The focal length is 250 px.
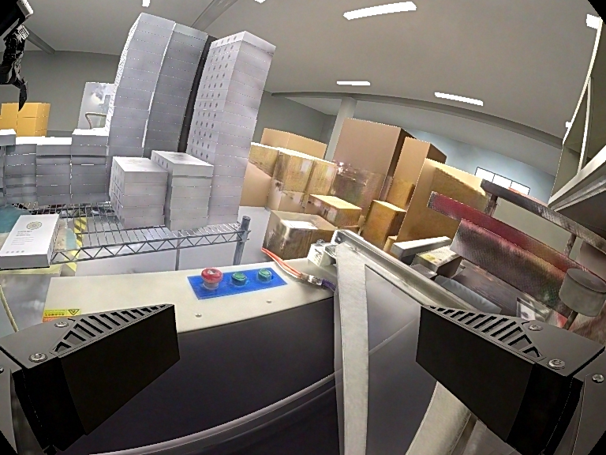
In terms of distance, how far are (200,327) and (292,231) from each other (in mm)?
1667

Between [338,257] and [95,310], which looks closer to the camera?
[95,310]

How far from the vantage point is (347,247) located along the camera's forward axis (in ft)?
2.035

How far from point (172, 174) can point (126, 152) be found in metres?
0.251

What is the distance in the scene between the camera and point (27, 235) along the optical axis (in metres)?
0.277

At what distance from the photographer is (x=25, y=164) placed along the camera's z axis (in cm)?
36.4

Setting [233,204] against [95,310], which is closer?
[95,310]

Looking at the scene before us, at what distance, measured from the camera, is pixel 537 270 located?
398 millimetres

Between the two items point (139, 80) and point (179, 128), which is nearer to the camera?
point (139, 80)

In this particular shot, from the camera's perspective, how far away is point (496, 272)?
480 millimetres

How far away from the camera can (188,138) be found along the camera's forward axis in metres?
0.703

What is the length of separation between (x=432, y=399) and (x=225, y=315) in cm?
32.2

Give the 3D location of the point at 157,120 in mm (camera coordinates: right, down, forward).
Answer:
(-440, -323, 624)

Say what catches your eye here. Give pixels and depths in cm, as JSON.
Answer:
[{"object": "white box", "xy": [51, 146], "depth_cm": 40.2}]

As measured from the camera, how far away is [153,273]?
15.83 inches

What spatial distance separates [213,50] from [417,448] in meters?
0.958

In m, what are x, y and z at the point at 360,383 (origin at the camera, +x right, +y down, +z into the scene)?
(0.064, 0.174, 0.238)

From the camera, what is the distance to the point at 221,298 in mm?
409
